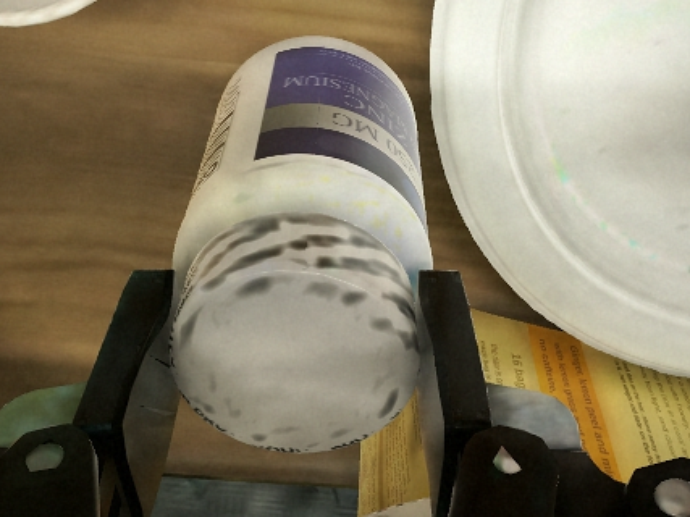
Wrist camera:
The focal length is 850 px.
point (63, 88) camera range (cm) ... 23.4
point (235, 23) camera range (cm) ... 22.4
point (467, 181) camera range (cm) ... 22.5
point (600, 419) camera range (cm) ... 24.8
point (464, 92) camera range (cm) ... 21.1
point (84, 311) camera range (cm) ... 28.0
